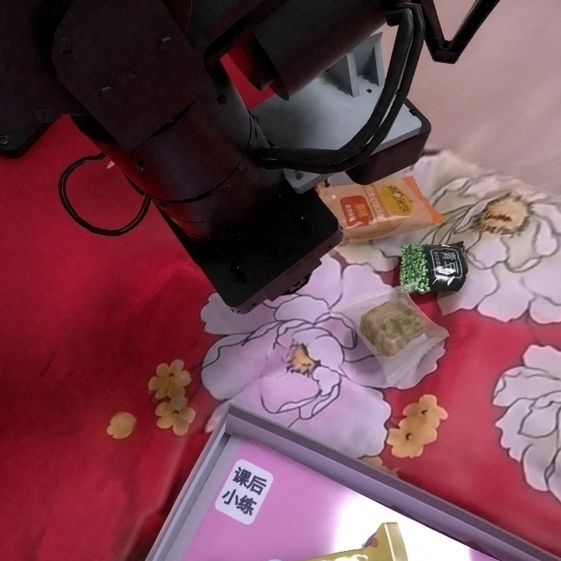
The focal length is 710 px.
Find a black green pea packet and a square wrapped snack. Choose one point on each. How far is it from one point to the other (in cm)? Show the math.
Black green pea packet: pixel (437, 264), depth ≈ 50.0 cm
Square wrapped snack: pixel (395, 346), depth ≈ 45.9 cm
Offset across the image ≈ 6.6 cm
Depth offset = 50.0 - 45.9 = 4.1 cm
Distance = √(offset across the image² + depth offset²) = √(6.6² + 4.1²) = 7.8 cm
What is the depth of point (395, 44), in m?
0.257
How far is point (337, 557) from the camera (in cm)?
38.7
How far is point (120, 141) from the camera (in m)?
0.222
